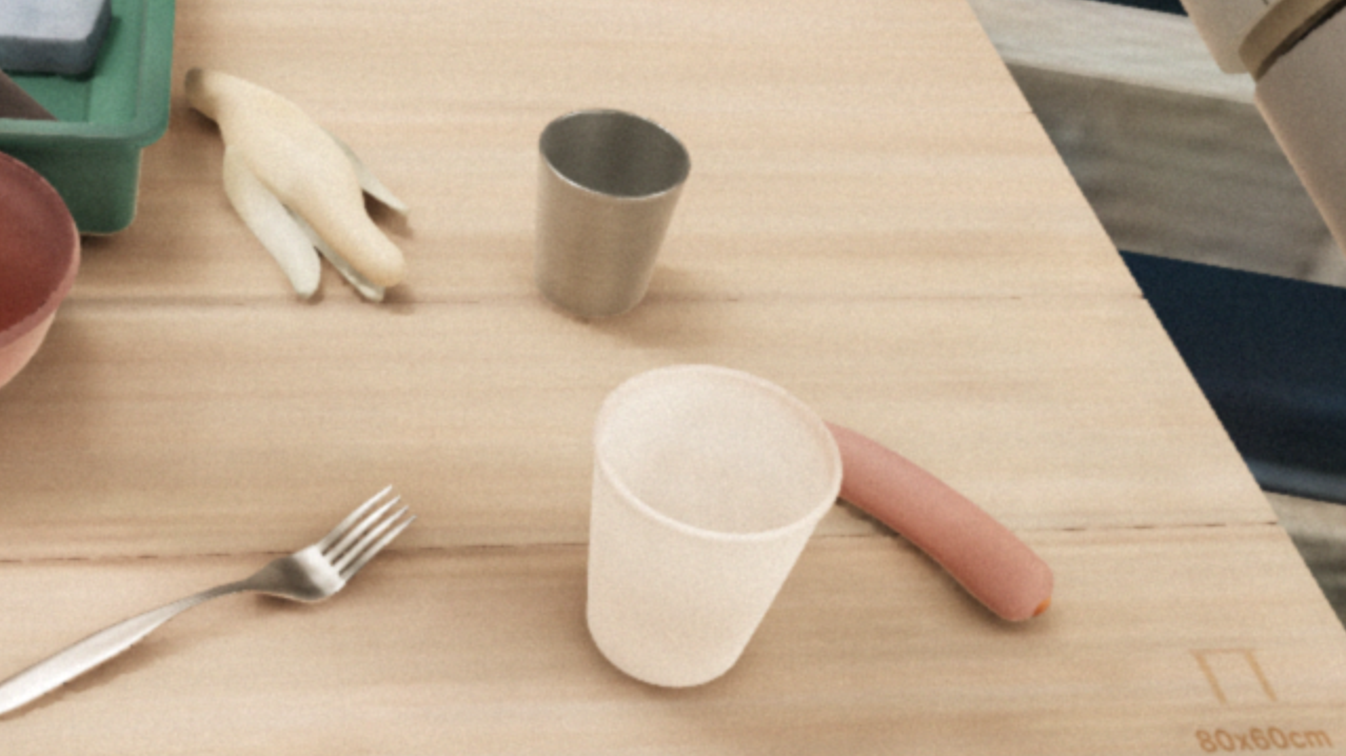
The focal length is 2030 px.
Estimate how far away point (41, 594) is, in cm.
76.1
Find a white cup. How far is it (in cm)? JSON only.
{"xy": [729, 468], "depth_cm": 76.4}
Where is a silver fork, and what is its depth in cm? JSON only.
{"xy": [15, 691], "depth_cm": 72.1}
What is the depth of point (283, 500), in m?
0.81
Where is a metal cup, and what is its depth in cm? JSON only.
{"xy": [592, 177], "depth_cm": 92.0}
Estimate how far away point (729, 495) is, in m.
0.77
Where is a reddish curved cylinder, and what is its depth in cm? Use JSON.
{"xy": [1014, 582], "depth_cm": 78.4}
